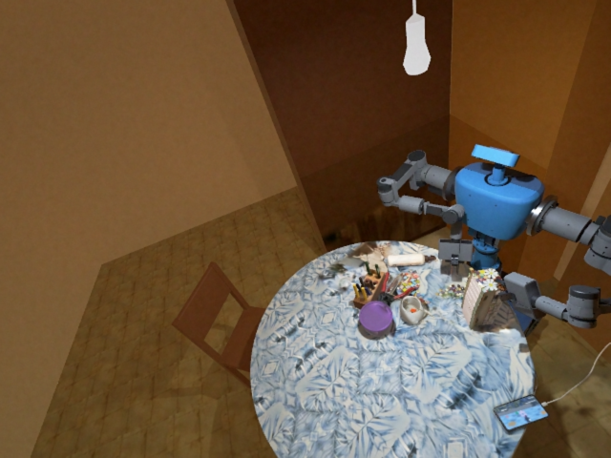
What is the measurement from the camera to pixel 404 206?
139.0 centimetres

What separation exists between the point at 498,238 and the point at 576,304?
0.501 m

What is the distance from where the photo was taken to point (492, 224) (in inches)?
49.26

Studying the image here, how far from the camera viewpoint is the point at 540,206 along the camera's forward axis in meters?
1.088

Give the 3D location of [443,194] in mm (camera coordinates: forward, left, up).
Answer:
(1379, -624, 158)

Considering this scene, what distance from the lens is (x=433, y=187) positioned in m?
1.490

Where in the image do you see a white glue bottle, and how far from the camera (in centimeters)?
[412, 260], 156.9 centimeters

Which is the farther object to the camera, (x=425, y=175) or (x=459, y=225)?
(x=425, y=175)

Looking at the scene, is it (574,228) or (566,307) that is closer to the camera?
(566,307)

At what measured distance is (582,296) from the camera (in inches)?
31.29

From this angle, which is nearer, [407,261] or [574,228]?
[574,228]

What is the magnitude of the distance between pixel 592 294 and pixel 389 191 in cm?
78.0

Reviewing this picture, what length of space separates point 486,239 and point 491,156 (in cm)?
45.3

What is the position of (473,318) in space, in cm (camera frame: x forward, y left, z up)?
(123.3, -67.7, -36.1)

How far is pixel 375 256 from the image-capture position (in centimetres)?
168.9

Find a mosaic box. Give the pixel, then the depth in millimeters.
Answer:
[476, 314], 1210 millimeters

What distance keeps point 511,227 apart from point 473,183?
225mm

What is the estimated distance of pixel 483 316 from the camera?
1.240 m

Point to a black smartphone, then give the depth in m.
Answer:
(529, 405), 1.055 m

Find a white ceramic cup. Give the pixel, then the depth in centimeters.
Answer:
(409, 315), 133.8 centimeters

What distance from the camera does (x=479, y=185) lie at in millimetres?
1210
